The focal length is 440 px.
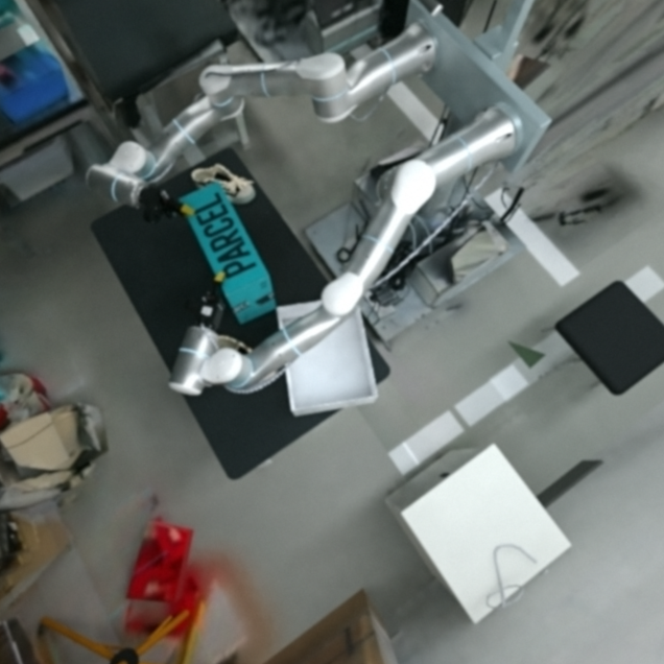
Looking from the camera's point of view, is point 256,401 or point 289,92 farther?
point 256,401

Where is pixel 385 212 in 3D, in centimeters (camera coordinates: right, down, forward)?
(14.9, -33.8, 124.9)

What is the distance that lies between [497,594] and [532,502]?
1.103 feet

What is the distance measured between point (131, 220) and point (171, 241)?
0.674 feet

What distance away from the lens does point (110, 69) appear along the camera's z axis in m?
2.064

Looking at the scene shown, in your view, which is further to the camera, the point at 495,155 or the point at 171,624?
the point at 171,624

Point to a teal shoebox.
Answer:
(218,213)

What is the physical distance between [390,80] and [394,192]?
1.606 feet

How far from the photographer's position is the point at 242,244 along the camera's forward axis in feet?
4.745

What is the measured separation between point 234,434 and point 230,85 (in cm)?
119.4

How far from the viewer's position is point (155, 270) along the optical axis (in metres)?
1.751

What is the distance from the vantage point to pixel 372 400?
5.088ft

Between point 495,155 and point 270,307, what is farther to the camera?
point 270,307

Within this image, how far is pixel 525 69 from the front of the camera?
6.920 feet

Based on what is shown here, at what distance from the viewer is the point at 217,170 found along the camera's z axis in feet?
5.920

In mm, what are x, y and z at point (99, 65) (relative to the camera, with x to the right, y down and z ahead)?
(-1116, -1280, 2071)

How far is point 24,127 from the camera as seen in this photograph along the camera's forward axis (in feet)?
6.499

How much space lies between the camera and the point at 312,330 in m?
1.319
